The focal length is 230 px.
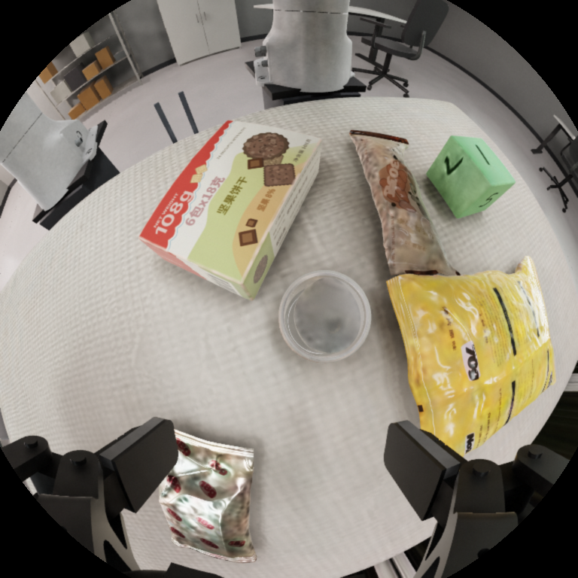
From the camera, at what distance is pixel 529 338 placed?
119 mm

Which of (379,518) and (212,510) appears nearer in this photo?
(212,510)

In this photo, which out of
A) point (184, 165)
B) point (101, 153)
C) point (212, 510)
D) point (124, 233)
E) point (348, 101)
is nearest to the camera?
point (212, 510)

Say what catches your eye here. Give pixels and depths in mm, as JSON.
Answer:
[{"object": "yellow snack bag", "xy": [482, 363], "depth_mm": 121}, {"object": "cookie box", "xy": [264, 176], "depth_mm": 158}, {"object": "silver snack bag", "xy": [200, 504], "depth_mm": 109}, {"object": "green cube", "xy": [484, 176], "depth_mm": 141}]

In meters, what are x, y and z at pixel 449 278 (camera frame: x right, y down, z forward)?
(0.133, -0.008, 0.155)

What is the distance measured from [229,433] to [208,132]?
1.146ft

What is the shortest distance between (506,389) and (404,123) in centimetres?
36.6

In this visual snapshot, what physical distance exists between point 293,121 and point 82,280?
0.34m

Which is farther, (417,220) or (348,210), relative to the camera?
(348,210)

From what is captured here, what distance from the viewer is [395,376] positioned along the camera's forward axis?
167mm

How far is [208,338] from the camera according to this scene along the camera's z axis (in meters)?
0.18

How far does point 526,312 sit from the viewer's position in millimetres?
127

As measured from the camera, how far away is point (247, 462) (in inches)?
5.35

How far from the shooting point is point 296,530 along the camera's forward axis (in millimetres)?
127

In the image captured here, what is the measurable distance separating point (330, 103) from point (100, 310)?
411mm

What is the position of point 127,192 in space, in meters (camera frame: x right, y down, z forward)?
(-0.209, -0.125, 0.223)

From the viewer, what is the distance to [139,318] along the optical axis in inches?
7.17

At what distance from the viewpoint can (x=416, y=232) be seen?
0.17 m
